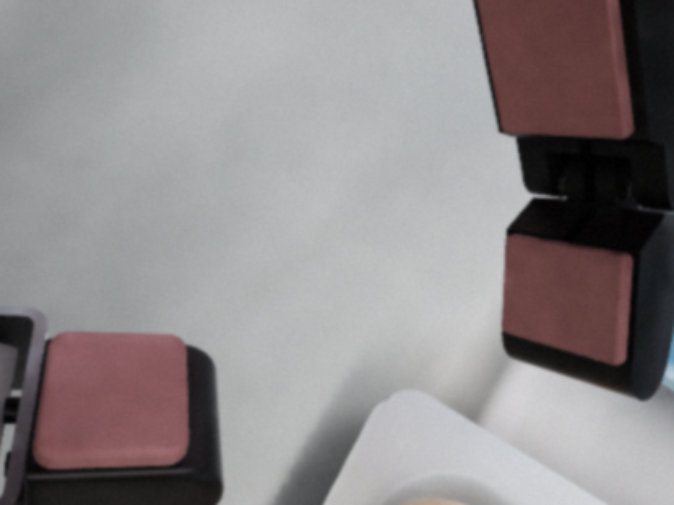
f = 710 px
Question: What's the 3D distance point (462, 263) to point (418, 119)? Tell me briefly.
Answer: Around 2.2 inches.

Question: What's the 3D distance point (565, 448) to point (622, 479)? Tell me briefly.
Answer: Around 0.8 inches.

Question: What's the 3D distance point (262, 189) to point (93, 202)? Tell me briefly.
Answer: Around 2.1 inches.

